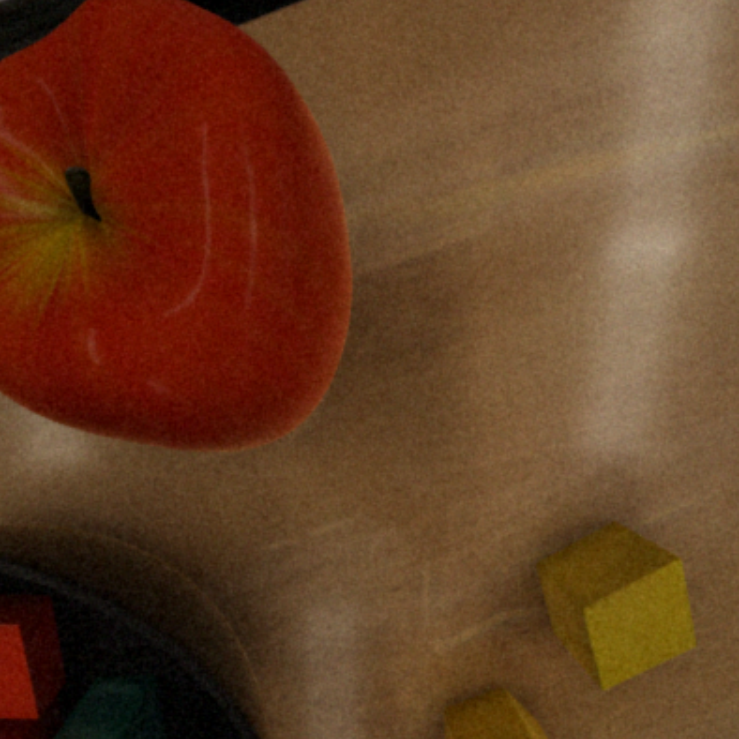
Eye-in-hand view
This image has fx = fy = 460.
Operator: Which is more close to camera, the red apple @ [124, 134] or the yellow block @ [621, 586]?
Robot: The red apple
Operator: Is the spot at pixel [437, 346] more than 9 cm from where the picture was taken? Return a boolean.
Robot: True
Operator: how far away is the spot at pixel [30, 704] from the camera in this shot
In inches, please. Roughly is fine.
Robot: ~5 in
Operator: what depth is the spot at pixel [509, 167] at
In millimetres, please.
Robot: ~164 mm
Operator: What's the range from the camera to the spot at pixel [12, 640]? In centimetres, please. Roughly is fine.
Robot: ~12 cm
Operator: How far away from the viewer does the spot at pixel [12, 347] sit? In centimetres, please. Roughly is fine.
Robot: ~7 cm
